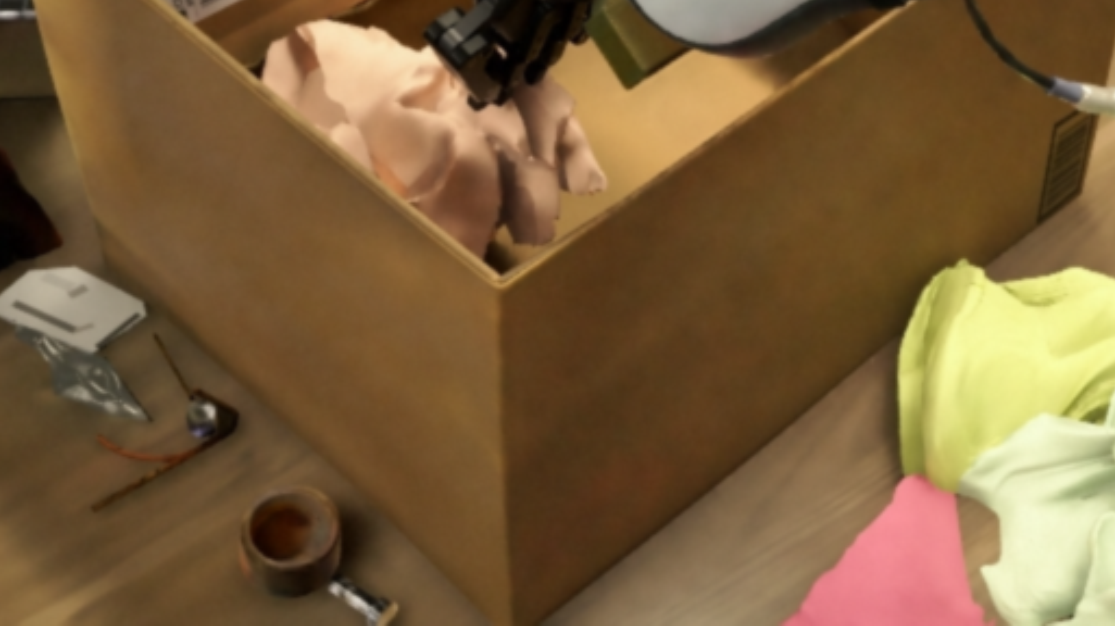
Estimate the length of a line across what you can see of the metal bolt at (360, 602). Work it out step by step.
True size ≈ 3.7 cm
Endpoints: (328, 587), (393, 618)
Size in the image = sqrt((393 - 328)^2 + (618 - 587)^2) = 72 px
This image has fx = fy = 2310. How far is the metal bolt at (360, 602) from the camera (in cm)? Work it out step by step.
Distance from the camera = focal length * true size / size in the image = 2310 * 3.7 / 72 = 118.7 cm
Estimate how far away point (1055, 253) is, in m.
1.356
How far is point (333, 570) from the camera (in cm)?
116.3
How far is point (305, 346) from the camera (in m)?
1.139
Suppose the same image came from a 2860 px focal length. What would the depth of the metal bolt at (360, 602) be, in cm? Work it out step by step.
Distance from the camera = focal length * true size / size in the image = 2860 * 3.7 / 72 = 147.0 cm
